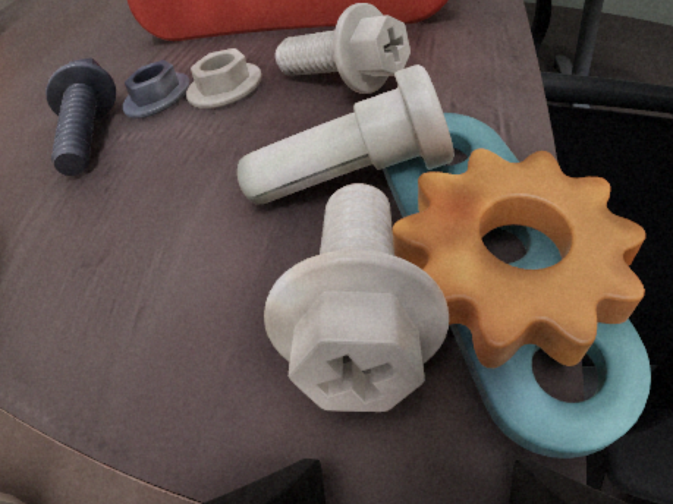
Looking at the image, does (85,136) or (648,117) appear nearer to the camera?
(85,136)

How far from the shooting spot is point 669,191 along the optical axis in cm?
41.1

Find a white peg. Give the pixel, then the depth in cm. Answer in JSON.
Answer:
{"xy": [381, 116], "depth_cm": 10.3}

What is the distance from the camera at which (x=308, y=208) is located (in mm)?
122

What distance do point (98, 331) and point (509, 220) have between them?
108 mm

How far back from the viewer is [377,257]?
0.068 m

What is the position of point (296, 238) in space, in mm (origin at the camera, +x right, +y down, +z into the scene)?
(-10, -4, 116)

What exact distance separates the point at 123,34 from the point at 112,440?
0.860 ft

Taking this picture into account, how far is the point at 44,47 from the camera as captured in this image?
0.283 meters

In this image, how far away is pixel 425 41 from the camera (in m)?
0.177

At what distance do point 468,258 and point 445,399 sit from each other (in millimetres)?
29

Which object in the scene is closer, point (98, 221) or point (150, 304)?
point (150, 304)

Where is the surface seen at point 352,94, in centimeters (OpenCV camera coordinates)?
(0.5, -5.7, 15.6)

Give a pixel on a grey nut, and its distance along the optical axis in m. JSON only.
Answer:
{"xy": [145, 97], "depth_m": 0.167}

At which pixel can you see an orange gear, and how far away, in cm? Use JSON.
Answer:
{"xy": [516, 295], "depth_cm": 7.5}

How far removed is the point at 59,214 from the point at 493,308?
0.147 meters

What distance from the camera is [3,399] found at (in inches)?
3.83

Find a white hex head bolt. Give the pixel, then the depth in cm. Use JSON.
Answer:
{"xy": [370, 44], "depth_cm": 13.1}

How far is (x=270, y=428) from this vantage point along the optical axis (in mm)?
86

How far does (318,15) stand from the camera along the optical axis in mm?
195

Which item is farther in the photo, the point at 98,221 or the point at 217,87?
the point at 217,87
